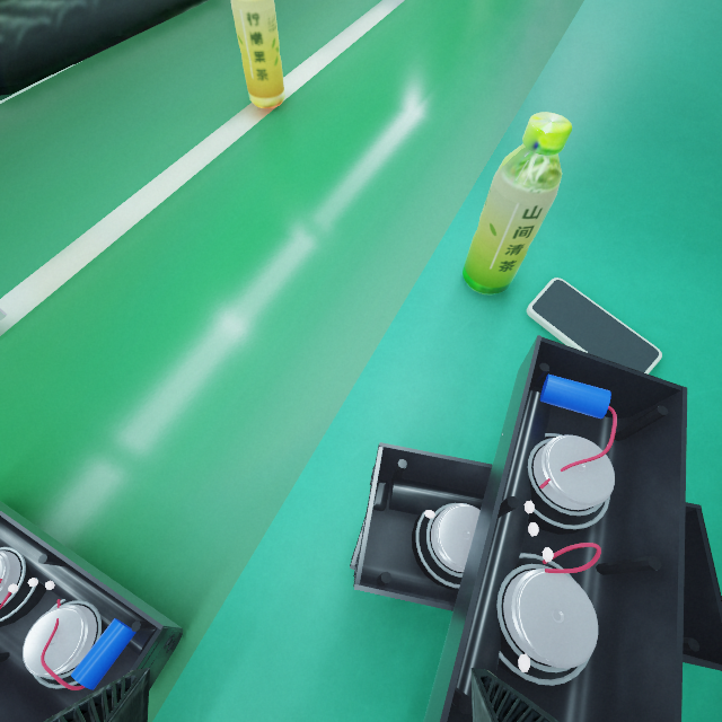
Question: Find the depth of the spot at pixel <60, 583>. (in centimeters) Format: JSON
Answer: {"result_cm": 32.5}

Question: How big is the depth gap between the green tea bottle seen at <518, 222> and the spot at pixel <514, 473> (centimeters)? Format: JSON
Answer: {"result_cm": 15.8}

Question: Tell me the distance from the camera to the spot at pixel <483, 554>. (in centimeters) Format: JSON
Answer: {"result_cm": 19.8}

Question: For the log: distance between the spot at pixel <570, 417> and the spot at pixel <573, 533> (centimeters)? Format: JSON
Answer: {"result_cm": 8.1}

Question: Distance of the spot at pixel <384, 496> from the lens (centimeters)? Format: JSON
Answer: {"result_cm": 31.9}

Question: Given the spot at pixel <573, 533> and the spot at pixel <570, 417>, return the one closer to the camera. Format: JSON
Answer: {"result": "spot at pixel <573, 533>"}

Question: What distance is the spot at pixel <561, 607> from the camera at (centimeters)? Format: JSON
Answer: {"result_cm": 20.3}

